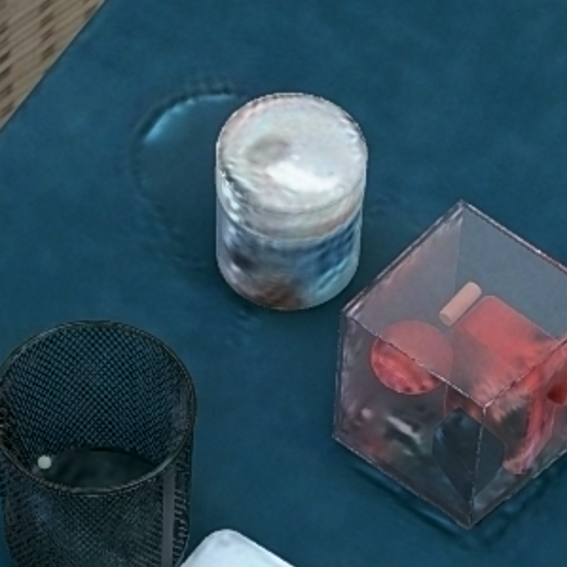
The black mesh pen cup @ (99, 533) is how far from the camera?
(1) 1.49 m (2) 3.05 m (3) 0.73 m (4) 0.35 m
(1) 1.49 m
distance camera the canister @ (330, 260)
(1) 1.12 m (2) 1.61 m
(2) 1.61 m
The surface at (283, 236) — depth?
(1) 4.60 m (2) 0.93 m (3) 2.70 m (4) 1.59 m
(4) 1.59 m
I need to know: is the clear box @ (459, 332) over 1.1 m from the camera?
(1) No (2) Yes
(2) Yes
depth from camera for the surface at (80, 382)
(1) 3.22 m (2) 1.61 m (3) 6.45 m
(2) 1.61 m
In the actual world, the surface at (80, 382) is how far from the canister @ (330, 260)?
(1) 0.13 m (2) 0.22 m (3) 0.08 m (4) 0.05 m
(1) 0.13 m
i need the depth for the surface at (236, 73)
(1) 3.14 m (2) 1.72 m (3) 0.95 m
(2) 1.72 m
